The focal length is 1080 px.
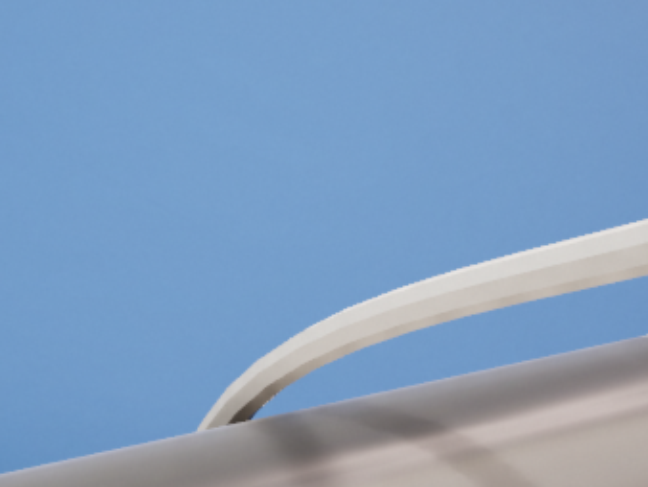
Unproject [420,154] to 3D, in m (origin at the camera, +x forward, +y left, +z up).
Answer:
(0.608, -0.053, 0.050)

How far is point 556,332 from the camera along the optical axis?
539 millimetres

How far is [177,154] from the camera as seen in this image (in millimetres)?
561

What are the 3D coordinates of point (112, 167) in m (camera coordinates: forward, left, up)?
(0.542, 0.108, 0.039)

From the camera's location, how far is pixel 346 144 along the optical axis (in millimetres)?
599

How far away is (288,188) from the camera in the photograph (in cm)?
56.3

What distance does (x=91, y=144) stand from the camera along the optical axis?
550 mm

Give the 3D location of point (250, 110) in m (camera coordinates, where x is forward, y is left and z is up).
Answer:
(0.600, 0.042, 0.075)

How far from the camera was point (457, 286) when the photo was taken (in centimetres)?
13.7

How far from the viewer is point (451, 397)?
0.166 m

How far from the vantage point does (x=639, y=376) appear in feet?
0.574

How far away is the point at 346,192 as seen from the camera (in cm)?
57.2
